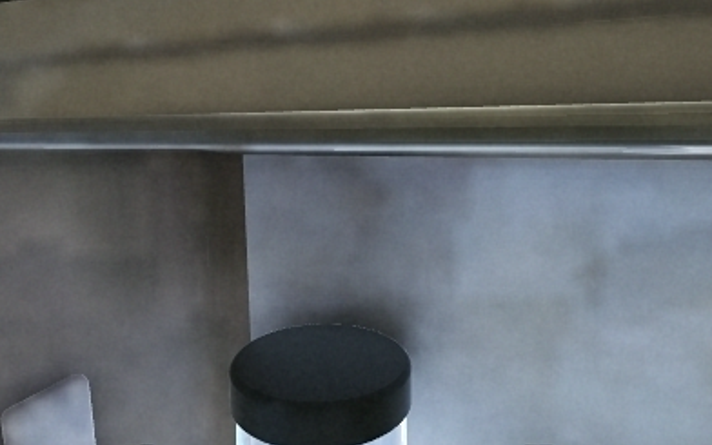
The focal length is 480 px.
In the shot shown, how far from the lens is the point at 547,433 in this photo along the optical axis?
5.86 inches

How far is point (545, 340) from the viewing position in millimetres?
144

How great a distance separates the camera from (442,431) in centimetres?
15.9

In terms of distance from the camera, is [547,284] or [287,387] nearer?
[287,387]

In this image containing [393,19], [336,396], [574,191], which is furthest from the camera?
[574,191]

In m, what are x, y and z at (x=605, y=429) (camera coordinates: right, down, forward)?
(0.075, 0.062, 0.144)

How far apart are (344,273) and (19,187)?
0.304 ft

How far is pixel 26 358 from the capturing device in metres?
0.117

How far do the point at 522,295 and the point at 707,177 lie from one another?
56mm

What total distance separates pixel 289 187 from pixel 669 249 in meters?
0.112

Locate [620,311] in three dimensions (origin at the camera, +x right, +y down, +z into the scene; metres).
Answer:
(0.075, 0.025, 0.137)

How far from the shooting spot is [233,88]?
9.6 centimetres

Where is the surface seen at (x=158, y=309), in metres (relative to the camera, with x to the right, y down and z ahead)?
(-0.065, 0.029, 0.156)

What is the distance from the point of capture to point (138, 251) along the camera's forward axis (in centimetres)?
14.7

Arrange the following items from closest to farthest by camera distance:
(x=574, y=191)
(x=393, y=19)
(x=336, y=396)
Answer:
1. (x=393, y=19)
2. (x=336, y=396)
3. (x=574, y=191)

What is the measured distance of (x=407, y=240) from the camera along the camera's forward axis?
15.1cm

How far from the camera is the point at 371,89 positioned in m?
0.086

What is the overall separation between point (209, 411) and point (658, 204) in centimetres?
16.3

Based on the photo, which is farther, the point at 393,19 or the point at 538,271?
the point at 538,271

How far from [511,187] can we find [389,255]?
0.042 metres

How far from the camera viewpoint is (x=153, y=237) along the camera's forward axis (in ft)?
0.497

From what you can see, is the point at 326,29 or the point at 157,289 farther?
the point at 157,289

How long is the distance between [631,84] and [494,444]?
0.124 m
